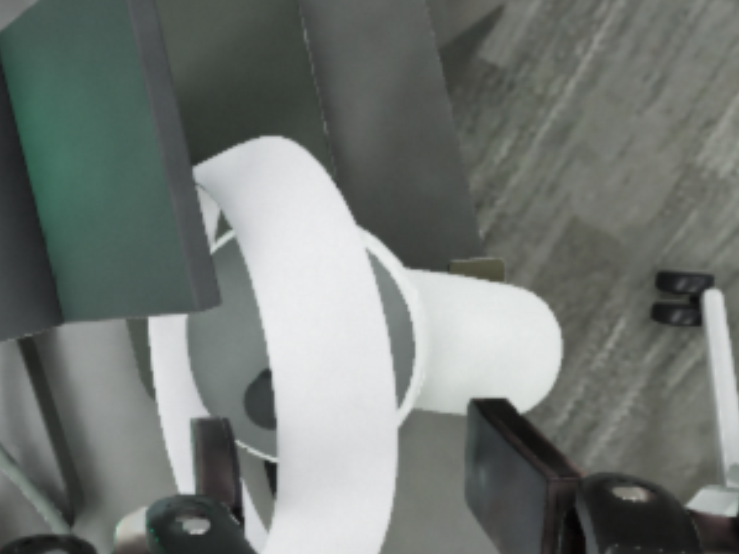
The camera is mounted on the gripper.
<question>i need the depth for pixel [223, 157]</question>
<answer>Roughly 19.1 centimetres from the viewpoint.</answer>
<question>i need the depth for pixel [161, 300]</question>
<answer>Roughly 15.8 centimetres from the viewpoint.</answer>
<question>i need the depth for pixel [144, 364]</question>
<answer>Roughly 31.0 centimetres from the viewpoint.</answer>
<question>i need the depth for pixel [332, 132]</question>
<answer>Roughly 30.5 centimetres from the viewpoint.</answer>
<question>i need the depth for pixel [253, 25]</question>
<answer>Roughly 29.6 centimetres from the viewpoint.</answer>
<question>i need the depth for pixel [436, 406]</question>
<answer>Roughly 24.9 centimetres from the viewpoint.</answer>
